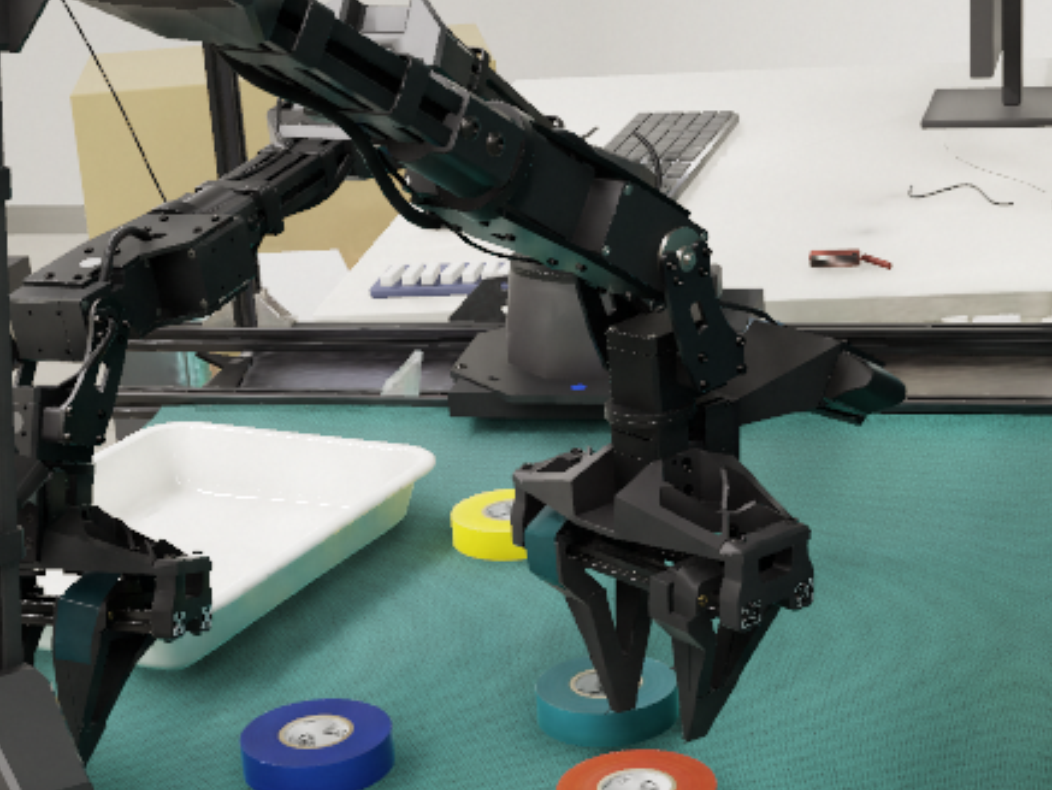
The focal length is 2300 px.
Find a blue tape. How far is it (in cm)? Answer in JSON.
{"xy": [343, 733], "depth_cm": 115.1}
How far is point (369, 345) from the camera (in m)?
1.825
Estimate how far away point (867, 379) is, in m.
1.001
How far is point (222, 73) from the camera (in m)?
1.776
